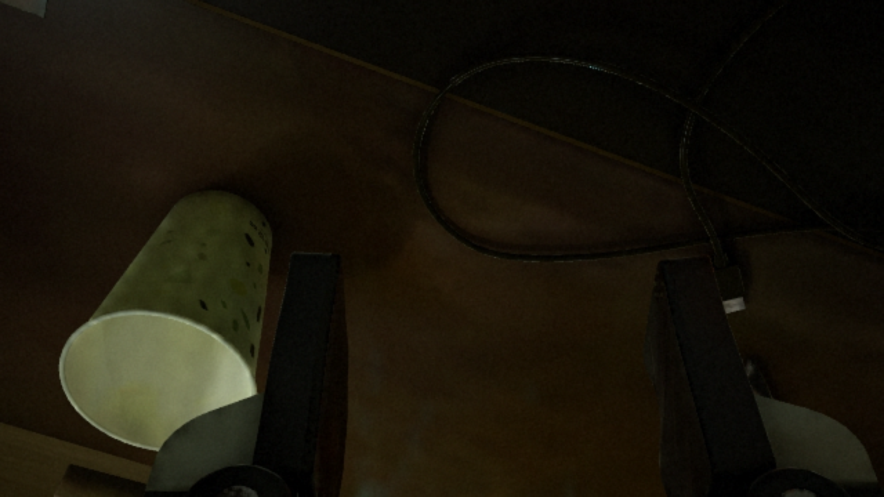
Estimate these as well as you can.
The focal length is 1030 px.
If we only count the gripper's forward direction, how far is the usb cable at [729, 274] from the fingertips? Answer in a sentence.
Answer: Measured along the approach axis, the fingertips are short of the usb cable at [729, 274] by 282 millimetres.
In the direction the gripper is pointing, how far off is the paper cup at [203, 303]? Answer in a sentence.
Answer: The forward offset of the paper cup at [203, 303] from the gripper's fingertips along the gripper's axis is 215 millimetres.
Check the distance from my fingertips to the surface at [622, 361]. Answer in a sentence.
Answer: Distance from the claw tips to the surface at [622, 361] is estimated at 449 millimetres.
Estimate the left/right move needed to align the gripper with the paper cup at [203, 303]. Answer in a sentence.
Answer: The lateral offset of the paper cup at [203, 303] from the gripper fingertips is 112 millimetres to the left.
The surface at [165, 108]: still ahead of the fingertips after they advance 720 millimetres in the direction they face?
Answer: Nope
